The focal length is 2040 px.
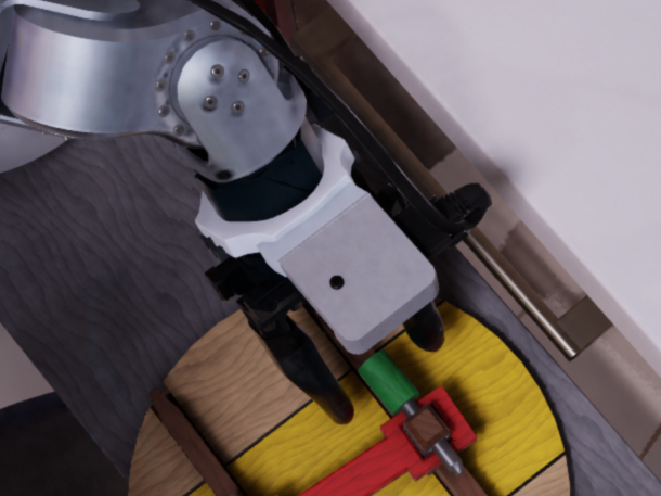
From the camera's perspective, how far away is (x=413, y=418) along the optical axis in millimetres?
885

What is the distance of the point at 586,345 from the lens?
3.069ft

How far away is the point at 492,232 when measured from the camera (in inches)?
41.29

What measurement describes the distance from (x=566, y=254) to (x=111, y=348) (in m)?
0.225

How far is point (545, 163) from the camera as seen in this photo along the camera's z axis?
0.867 metres

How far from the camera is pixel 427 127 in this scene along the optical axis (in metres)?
1.010

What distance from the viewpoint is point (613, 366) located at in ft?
3.349

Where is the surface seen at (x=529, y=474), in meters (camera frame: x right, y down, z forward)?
(0.090, 0.102, 0.922)

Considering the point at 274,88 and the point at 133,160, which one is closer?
the point at 274,88

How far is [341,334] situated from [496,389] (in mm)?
179

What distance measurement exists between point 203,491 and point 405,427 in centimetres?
10.2

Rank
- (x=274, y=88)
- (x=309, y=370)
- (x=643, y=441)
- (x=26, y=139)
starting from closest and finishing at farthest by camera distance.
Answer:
1. (x=274, y=88)
2. (x=309, y=370)
3. (x=26, y=139)
4. (x=643, y=441)

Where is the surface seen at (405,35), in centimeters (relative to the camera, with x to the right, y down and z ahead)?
(3.3, -9.2, 88.4)

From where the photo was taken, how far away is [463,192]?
0.795m

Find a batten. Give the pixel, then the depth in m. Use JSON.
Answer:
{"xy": [467, 488], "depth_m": 0.904}

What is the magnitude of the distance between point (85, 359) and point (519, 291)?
0.205 meters

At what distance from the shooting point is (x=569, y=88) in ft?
2.870

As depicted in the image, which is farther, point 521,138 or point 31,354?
point 31,354
